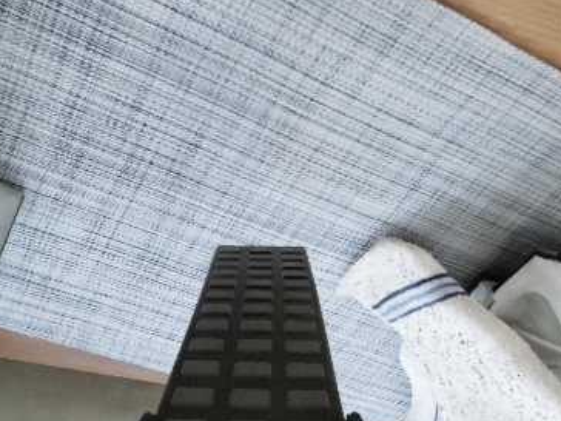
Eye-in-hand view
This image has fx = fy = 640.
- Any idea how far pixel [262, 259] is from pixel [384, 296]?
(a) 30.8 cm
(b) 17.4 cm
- b
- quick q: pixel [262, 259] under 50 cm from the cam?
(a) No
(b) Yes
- b
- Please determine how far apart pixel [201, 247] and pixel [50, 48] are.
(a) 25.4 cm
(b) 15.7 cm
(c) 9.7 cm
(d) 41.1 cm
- b
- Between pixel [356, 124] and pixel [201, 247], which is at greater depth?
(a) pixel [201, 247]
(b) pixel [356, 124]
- a
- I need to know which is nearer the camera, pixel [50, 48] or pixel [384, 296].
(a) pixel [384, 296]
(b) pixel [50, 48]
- b
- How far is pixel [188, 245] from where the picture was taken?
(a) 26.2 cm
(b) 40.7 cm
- b
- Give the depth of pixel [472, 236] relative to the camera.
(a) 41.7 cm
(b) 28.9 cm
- a
